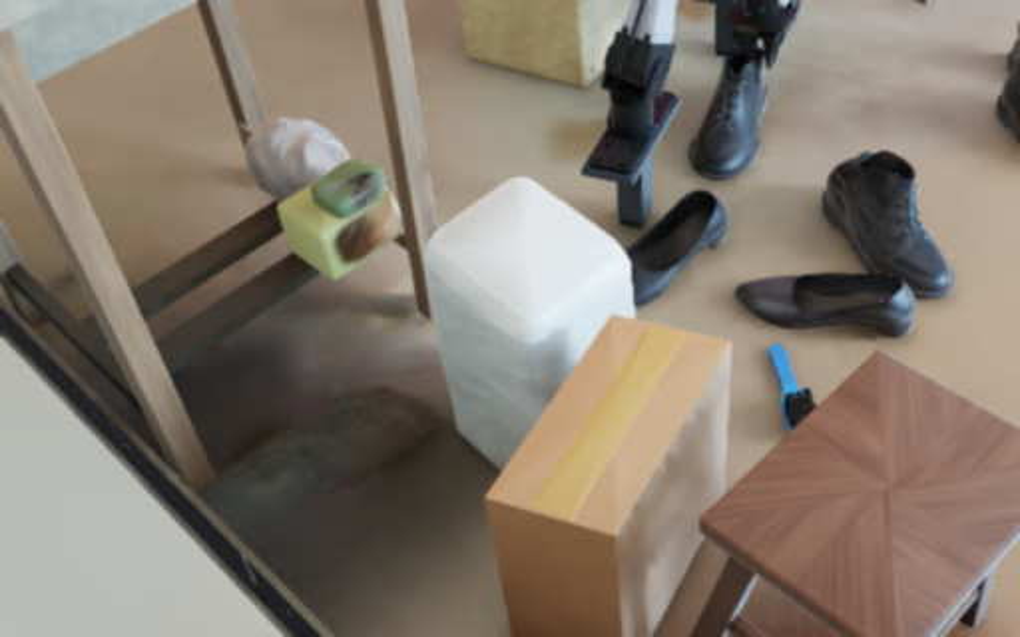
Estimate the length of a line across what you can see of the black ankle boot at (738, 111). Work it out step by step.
True size ≈ 8.9 cm
Endpoints: (711, 101), (760, 120)
Apparent size = sqrt((760 - 711)^2 + (120 - 101)^2) = 53 px
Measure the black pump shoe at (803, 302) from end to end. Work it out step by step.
True size ≈ 24.7 cm
Endpoints: (737, 300), (913, 307)
Apparent size = sqrt((913 - 737)^2 + (307 - 300)^2) = 176 px
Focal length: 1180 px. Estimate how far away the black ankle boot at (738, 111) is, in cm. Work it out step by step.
Depth = focal length * true size / apparent size = 1180 * 8.9 / 53 = 198.2 cm
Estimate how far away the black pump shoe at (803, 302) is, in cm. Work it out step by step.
Depth = focal length * true size / apparent size = 1180 * 24.7 / 176 = 165.6 cm
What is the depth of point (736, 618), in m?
1.235
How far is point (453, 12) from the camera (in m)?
2.395
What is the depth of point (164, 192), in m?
2.073
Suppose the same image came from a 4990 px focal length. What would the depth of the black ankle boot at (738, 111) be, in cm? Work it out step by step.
Depth = focal length * true size / apparent size = 4990 * 8.9 / 53 = 837.9 cm
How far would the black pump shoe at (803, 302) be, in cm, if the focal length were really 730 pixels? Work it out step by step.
Depth = focal length * true size / apparent size = 730 * 24.7 / 176 = 102.4 cm
